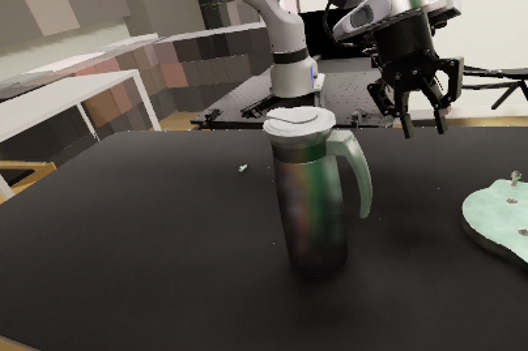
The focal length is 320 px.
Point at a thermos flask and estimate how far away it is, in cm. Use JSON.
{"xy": [319, 239], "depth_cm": 42.4}
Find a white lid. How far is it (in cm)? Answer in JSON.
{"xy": [323, 119], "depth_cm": 36.6}
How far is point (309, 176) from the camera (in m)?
0.379
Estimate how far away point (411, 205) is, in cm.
56.1
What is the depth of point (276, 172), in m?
0.405
